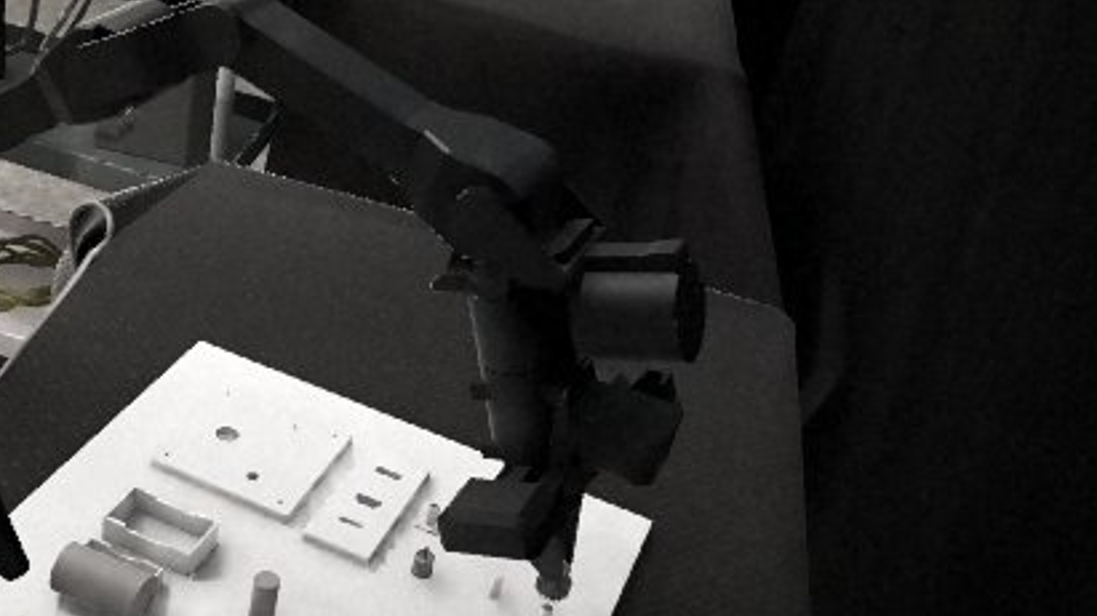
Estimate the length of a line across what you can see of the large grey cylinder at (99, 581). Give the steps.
True span ≈ 6.4 cm
Opposite edges: (56, 561), (151, 605)
Span in pixels = √((151 - 56)² + (605 - 561)²) = 105 px
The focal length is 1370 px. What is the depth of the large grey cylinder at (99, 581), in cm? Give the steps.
Distance = focal length · true span / span in pixels = 1370 · 6.4 / 105 = 83.5 cm
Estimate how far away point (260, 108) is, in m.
2.25
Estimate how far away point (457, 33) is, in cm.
195.4
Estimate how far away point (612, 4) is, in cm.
200.7
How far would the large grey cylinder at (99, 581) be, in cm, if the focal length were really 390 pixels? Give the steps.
Distance = focal length · true span / span in pixels = 390 · 6.4 / 105 = 23.8 cm
